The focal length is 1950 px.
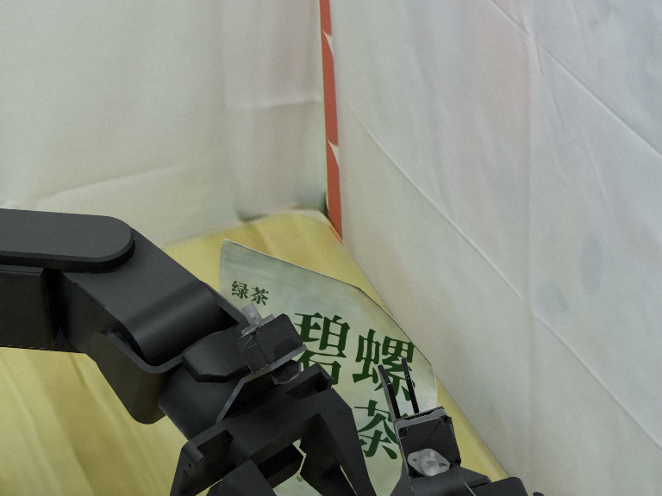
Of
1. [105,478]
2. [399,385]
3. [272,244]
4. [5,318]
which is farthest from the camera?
[272,244]

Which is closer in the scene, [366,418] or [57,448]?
[366,418]

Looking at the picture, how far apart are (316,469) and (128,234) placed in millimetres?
180

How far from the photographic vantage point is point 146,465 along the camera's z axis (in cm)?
141.7

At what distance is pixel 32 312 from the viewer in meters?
1.174

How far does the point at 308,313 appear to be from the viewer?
1288mm

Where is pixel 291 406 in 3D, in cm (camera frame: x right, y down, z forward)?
(-2.2, 9.0, 111.0)

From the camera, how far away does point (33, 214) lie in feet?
3.879

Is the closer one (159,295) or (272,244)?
(159,295)

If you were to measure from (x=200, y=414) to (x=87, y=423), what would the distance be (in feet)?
1.184

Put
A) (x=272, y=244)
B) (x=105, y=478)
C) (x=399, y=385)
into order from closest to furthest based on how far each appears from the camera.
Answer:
(x=399, y=385)
(x=105, y=478)
(x=272, y=244)

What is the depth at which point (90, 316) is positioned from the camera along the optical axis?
3.785 ft

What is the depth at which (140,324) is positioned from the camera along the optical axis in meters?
1.126

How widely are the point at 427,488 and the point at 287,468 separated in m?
0.222

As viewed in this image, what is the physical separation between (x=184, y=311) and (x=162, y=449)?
31.4 centimetres

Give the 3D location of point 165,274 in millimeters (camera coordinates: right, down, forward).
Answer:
(-98, 16, 1157)

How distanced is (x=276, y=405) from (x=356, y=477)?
0.061 m

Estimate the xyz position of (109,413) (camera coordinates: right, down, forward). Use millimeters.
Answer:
(-166, 124, 1461)

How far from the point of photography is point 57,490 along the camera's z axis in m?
1.401

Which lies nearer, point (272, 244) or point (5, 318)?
point (5, 318)

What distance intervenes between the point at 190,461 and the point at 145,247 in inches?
6.12

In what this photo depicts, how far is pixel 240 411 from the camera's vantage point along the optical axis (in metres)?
1.099

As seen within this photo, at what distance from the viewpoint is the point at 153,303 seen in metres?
1.137
